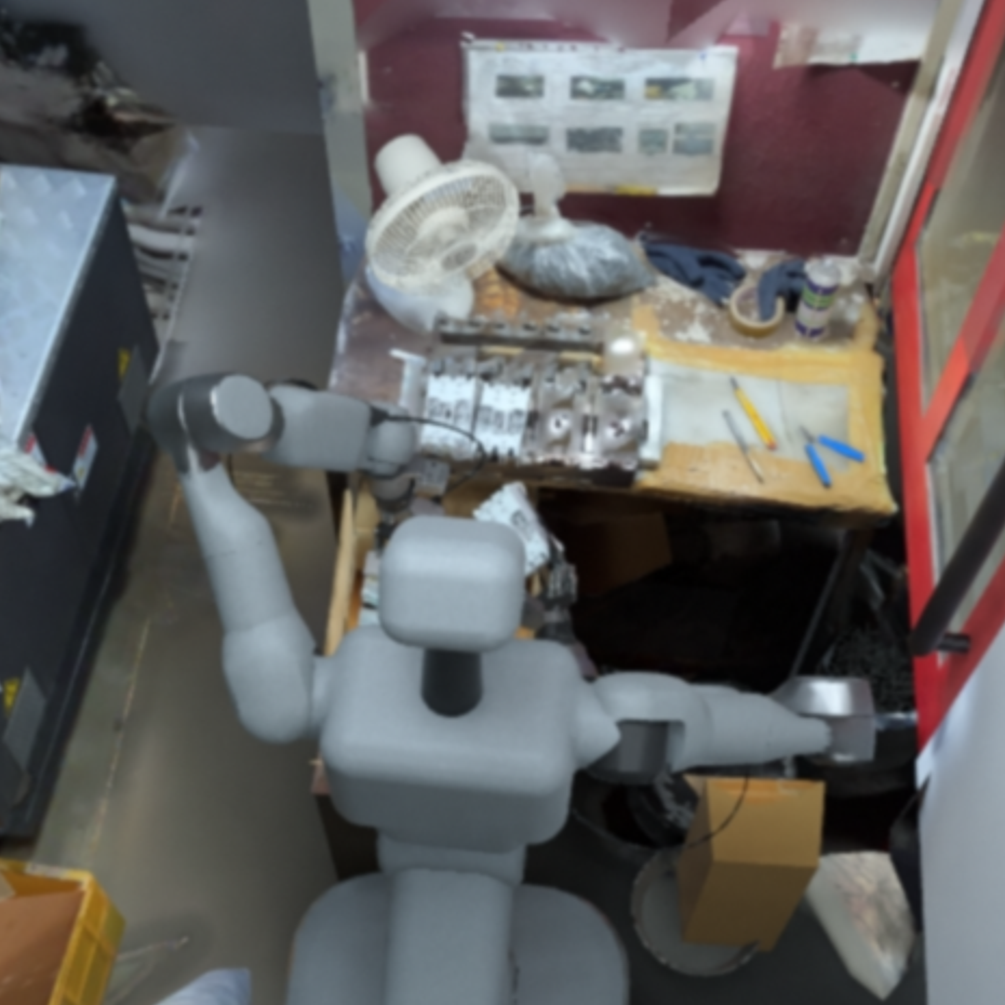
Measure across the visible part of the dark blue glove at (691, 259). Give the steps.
True size ~ 17.3 cm
Endpoints: (658, 240), (738, 287)
Apparent size = sqrt((738 - 658)**2 + (287 - 240)**2) = 93 px
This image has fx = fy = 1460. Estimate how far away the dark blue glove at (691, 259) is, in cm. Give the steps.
Depth = focal length * true size / apparent size = 1460 * 17.3 / 93 = 271.6 cm
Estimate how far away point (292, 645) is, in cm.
171.6
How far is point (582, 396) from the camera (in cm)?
241.8
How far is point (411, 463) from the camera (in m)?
2.055
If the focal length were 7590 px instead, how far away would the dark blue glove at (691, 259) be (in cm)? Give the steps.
Depth = focal length * true size / apparent size = 7590 * 17.3 / 93 = 1411.9 cm
